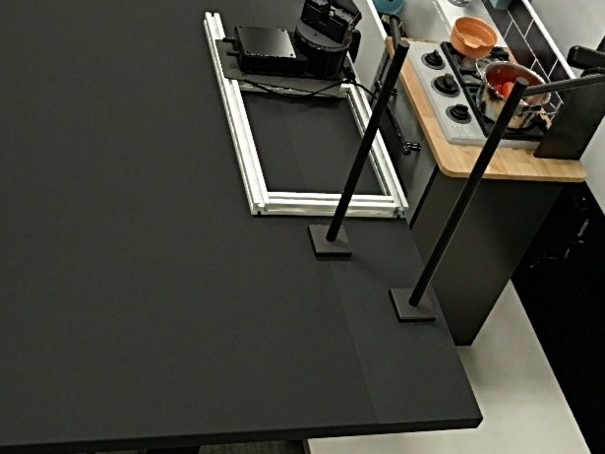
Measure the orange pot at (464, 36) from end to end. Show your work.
True span ≈ 8.8 cm
Opposite edges: (452, 26), (493, 47)
Apparent span = sqrt((493 - 452)^2 + (47 - 26)^2) = 46 px
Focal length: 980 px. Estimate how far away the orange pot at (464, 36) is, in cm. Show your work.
Depth = focal length * true span / apparent span = 980 * 8.8 / 46 = 187.5 cm
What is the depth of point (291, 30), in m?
1.90
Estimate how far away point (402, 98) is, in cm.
189.3
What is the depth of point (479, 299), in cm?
208.0
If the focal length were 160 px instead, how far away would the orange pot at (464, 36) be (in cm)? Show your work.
Depth = focal length * true span / apparent span = 160 * 8.8 / 46 = 30.6 cm
